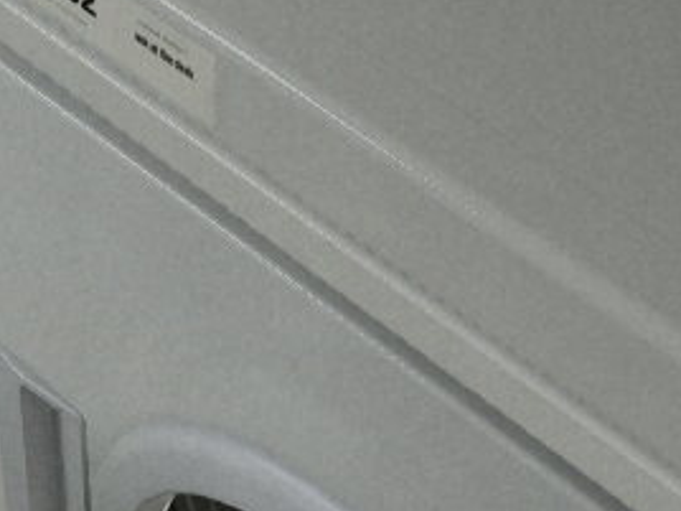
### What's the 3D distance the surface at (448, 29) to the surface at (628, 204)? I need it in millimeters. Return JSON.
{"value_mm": 102}

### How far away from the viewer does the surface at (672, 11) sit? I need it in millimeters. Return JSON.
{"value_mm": 667}

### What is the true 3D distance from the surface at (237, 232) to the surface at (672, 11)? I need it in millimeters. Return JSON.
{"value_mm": 169}

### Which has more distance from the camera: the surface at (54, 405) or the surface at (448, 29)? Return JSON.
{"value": "surface at (54, 405)"}

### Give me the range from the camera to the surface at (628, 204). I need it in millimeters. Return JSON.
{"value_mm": 588}

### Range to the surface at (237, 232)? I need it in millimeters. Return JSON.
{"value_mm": 685}

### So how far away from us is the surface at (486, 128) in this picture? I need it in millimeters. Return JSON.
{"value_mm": 612}

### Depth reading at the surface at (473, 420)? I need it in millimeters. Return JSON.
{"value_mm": 624}

